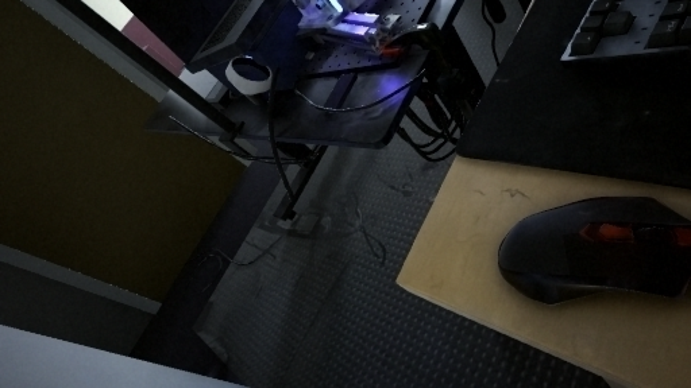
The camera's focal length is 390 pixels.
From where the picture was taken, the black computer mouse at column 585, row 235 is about 0.24 m away.
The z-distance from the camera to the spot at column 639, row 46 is 0.30 m.
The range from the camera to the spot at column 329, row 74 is 0.71 m.
